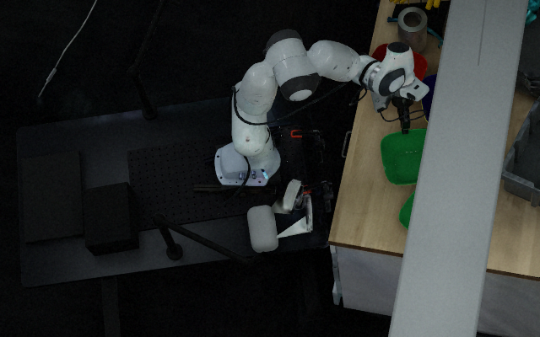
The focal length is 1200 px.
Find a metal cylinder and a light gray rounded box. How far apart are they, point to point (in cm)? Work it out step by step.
Metal cylinder: pixel (408, 16), depth ~ 415.0 cm
Light gray rounded box: pixel (265, 230), depth ~ 394.6 cm
Difference in the image plane ~ 88.4 cm
Depth difference = 415.0 - 394.6 = 20.4 cm
Distance = sqrt(difference in the image plane**2 + depth difference**2) = sqrt(88.4**2 + 20.4**2) = 90.7 cm
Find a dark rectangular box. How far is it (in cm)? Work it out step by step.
Pixel: (118, 206)
Opposite edges: (107, 185), (113, 253)
Span in the image = sqrt((113 - 107)**2 + (253 - 185)**2) = 68 px
Actual span ~ 23.0 cm
Distance = focal length * actual span / span in the image = 1200 * 23.0 / 68 = 405.9 cm
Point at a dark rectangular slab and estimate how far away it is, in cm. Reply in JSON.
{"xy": [54, 192], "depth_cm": 414.1}
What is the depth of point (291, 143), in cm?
414.2
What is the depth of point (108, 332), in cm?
472.7
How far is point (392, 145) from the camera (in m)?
4.05
